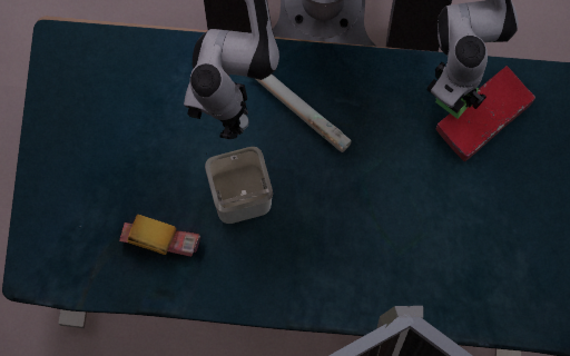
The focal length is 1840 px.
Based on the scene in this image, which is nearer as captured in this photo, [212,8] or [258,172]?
[258,172]

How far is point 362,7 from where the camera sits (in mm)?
5223

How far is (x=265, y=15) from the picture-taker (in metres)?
3.995

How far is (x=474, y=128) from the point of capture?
4.472 m

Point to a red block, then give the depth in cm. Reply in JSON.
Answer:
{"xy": [500, 99], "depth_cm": 448.9}

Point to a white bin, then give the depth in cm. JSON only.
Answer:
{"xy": [246, 174], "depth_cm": 449.6}

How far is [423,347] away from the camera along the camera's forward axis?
3523mm

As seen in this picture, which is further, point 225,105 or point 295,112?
point 295,112

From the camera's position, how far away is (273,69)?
13.256 feet

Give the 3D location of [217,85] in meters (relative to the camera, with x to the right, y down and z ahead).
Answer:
(-0.146, -0.202, 3.983)

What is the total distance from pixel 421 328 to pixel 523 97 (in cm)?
128.2

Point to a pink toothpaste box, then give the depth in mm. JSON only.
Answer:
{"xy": [182, 243], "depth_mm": 4416}

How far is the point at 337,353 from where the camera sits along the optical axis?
333.6cm

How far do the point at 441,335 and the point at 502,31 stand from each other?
1041mm

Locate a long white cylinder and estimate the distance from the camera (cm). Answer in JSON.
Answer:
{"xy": [271, 82], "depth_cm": 451.2}

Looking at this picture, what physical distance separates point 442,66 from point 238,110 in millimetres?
532

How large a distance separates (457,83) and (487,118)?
29.5 centimetres

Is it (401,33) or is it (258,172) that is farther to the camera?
(401,33)

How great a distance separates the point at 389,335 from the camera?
10.970ft

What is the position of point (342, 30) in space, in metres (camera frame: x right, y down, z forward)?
(0.162, -0.417, 5.197)

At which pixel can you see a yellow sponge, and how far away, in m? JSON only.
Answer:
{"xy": [146, 230], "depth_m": 4.390}

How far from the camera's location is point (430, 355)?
11.813 ft
